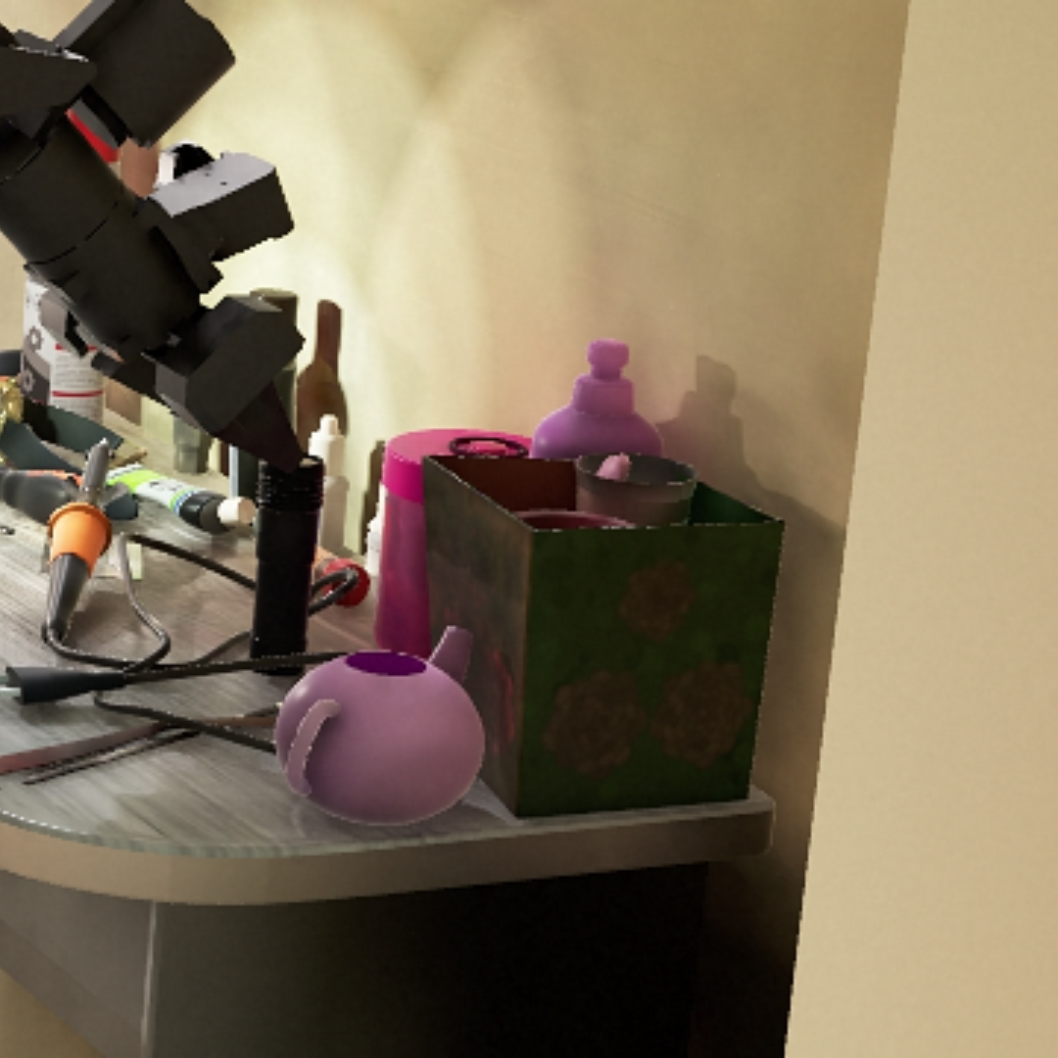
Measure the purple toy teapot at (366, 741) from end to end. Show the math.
Physical size: about 8.8 cm
Edge pixels: (279, 766), (478, 711)
Size in pixels = sqrt((478 - 279)^2 + (766 - 711)^2) = 206 px
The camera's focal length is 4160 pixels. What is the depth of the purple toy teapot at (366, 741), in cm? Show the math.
Depth = focal length * physical size / size in pixels = 4160 * 8.8 / 206 = 177.7 cm
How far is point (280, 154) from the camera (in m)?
2.285
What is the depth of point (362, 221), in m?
2.204
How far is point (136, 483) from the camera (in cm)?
227.3
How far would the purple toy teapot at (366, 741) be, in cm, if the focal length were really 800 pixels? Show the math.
Depth = focal length * physical size / size in pixels = 800 * 8.8 / 206 = 34.2 cm
